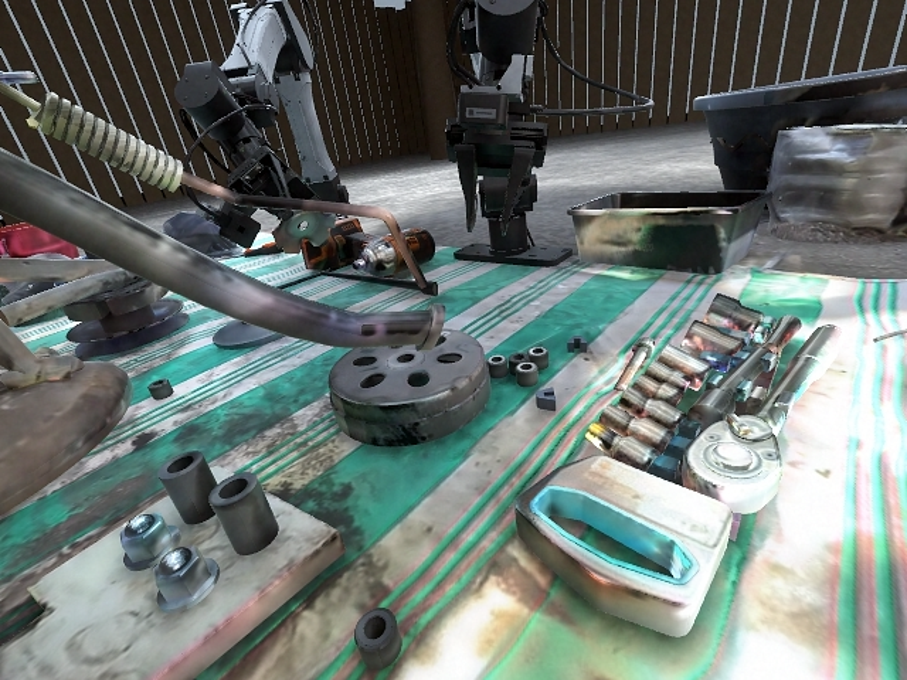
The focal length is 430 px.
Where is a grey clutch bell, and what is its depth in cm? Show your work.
Position in the image: (374, 414)
Edges: (333, 408), (488, 374)
Size in pixels = √((488 − 333)² + (408 − 374)²) = 159 px
True size ≈ 12.7 cm
Depth = focal length × true size / size in pixels = 430 × 12.7 / 159 = 34.3 cm
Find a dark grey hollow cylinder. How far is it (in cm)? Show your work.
Position in the image: (245, 499)
Edges: (227, 477), (263, 549)
Size in pixels = √((263 − 227)² + (549 − 477)²) = 80 px
True size ≈ 4.4 cm
Depth = focal length × true size / size in pixels = 430 × 4.4 / 80 = 23.7 cm
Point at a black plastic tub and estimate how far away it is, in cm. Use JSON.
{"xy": [717, 224], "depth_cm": 50.1}
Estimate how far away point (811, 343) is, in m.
0.33
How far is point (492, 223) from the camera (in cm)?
69.6
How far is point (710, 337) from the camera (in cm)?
35.7
